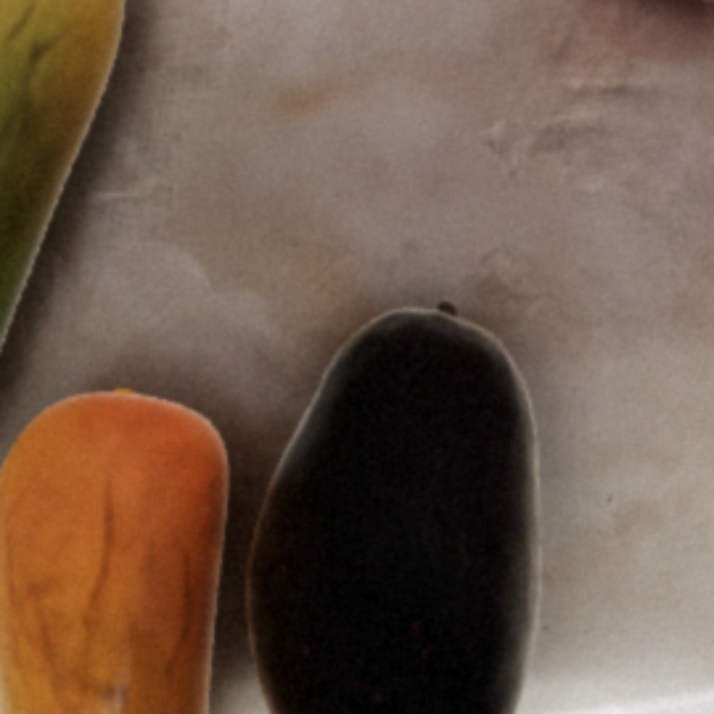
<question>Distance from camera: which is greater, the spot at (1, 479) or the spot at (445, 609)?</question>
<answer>spot at (1, 479)</answer>
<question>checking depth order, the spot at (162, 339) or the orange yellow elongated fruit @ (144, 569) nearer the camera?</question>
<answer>orange yellow elongated fruit @ (144, 569)</answer>
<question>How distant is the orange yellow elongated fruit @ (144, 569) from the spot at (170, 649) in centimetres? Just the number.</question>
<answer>1.5</answer>
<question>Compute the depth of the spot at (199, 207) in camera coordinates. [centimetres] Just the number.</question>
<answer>17.1</answer>
